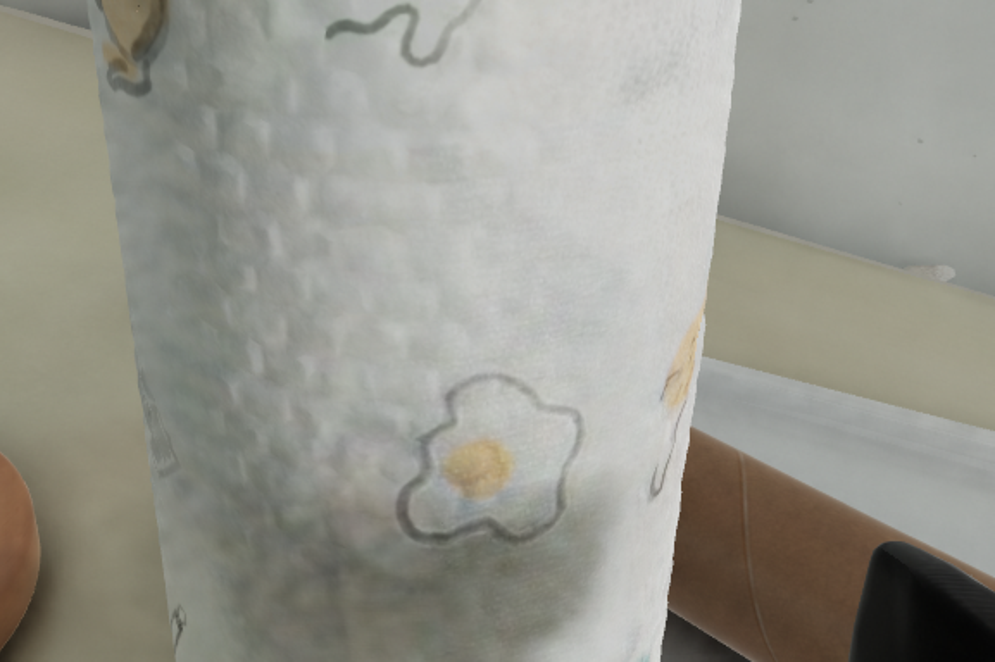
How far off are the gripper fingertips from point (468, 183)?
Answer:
Approximately 2 inches
